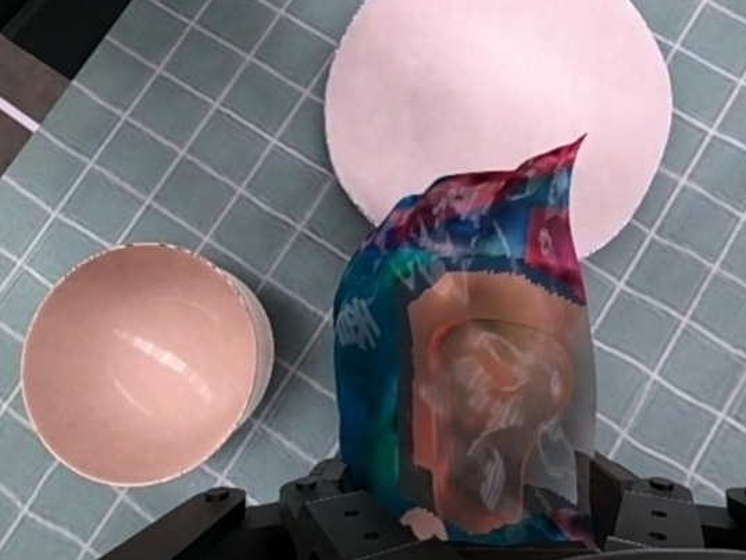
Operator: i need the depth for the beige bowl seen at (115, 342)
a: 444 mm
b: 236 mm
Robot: b
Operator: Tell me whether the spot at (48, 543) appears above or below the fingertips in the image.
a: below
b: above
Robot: a
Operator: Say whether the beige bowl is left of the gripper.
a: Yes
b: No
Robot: a
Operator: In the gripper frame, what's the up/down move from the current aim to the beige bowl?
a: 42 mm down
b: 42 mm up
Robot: b
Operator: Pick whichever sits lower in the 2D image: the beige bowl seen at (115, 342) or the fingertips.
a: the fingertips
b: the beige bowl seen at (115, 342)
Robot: a
